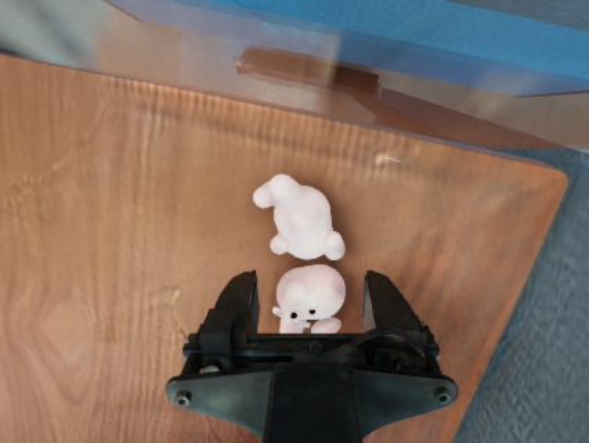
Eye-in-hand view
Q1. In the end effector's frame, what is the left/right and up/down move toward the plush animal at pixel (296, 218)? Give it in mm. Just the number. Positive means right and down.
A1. -8, -36

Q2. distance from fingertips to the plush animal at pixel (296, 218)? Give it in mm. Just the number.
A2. 38

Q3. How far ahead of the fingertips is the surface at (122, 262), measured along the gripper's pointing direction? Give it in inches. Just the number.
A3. 1.4

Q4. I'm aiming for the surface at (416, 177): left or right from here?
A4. right

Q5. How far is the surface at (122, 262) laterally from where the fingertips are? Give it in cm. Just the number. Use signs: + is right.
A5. -11.3

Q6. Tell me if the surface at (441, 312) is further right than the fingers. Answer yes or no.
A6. Yes

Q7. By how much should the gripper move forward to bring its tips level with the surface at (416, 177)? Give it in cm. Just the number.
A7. 3.9

